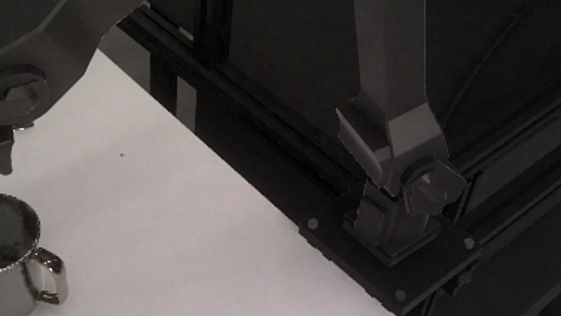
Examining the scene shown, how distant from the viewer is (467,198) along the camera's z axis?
1071mm

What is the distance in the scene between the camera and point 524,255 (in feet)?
5.148

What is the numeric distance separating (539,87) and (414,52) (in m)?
0.426

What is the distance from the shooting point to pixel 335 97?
3.467 feet

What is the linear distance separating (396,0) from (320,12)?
0.534 metres

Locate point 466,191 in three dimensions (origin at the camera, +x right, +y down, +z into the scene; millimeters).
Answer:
(199, 36, 1046)

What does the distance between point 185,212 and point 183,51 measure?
10.70 inches

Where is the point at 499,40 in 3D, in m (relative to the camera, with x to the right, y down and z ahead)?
(0.255, -0.136, 1.148)

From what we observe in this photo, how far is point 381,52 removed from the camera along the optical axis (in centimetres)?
67.0

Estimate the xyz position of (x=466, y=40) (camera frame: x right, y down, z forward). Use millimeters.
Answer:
(219, -137, 1154)

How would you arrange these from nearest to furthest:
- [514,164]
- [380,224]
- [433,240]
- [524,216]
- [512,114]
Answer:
[380,224], [433,240], [524,216], [512,114], [514,164]

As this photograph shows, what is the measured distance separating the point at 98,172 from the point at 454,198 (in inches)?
13.26

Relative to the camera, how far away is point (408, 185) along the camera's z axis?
754 mm

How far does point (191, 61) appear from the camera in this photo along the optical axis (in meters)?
1.085

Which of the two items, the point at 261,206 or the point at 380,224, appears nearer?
the point at 380,224

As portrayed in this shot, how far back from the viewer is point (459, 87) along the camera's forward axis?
1091 mm

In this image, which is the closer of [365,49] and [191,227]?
[365,49]

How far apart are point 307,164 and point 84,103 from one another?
0.784 feet

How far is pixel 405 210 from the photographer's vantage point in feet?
2.660

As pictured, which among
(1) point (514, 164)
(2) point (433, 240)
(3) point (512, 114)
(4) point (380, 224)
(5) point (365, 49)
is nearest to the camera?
(5) point (365, 49)

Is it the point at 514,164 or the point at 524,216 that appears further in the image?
the point at 514,164

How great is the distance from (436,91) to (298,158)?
18.3cm

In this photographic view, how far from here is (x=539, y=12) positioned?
1210mm
